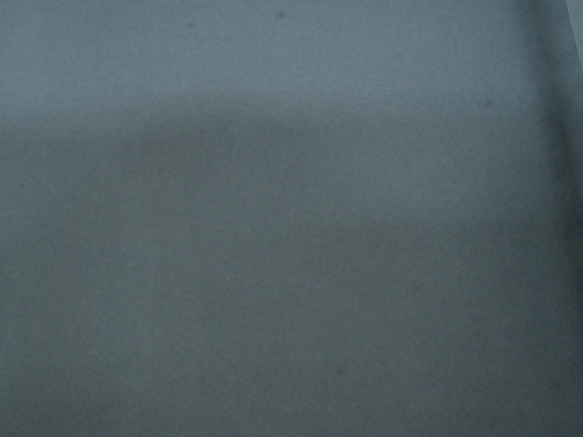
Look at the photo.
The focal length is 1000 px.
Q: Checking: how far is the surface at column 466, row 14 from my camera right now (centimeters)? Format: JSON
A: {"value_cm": 11.2}
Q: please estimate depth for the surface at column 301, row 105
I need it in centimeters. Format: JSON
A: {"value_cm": 10.3}
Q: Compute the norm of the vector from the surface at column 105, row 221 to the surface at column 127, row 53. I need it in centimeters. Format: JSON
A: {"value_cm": 2.1}
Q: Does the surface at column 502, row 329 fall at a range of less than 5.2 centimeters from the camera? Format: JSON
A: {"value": false}
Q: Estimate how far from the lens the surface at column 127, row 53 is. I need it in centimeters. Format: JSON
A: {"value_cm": 10.6}
